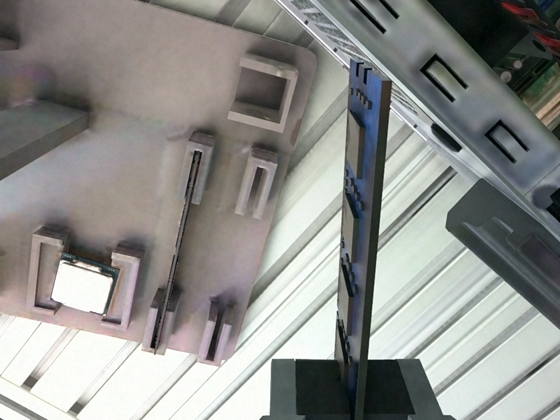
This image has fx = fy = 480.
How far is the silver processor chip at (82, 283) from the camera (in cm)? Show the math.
Real size ≈ 3.6 cm
Opposite edges: (55, 275), (113, 293)
Size in the image = √((113 − 55)² + (293 − 275)²) = 61 px
Depth = focal length × real size ÷ size in the image = 480 × 3.6 ÷ 61 = 28.3 cm
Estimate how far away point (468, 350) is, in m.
0.35
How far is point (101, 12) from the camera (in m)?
0.26
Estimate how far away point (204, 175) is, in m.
0.27
